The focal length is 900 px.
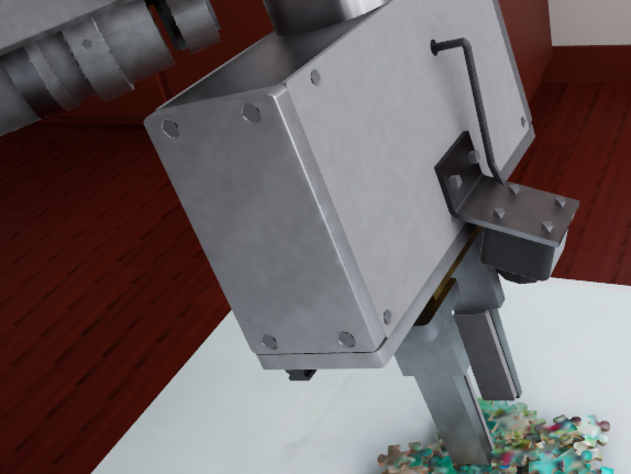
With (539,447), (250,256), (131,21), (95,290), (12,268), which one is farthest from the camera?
(12,268)

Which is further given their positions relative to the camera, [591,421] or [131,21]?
[131,21]

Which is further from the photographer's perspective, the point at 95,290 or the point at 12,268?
the point at 12,268

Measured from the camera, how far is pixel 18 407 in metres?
1.705

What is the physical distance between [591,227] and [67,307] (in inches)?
43.15

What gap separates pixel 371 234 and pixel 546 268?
0.069m

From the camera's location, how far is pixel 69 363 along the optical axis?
1783mm

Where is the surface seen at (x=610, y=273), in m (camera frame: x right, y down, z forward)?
(0.546, 0.068, 1.630)

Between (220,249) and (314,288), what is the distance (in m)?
0.029

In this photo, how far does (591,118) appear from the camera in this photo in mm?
2148

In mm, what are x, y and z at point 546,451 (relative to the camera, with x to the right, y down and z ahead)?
(87, 80, 333)

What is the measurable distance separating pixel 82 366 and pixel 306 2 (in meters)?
1.593

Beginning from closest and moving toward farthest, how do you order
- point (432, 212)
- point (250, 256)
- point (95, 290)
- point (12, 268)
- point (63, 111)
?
point (250, 256) < point (432, 212) < point (63, 111) < point (95, 290) < point (12, 268)

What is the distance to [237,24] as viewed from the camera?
2148 mm

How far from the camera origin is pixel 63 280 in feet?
6.721

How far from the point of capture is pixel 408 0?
276 millimetres

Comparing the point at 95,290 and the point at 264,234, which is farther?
the point at 95,290

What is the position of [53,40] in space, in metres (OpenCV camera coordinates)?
(-0.140, -0.106, 0.501)

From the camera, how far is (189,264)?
6.526 ft

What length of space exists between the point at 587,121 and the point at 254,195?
203.7cm

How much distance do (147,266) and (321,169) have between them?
5.999 feet

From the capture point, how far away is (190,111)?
232 mm

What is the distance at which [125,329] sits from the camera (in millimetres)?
1836
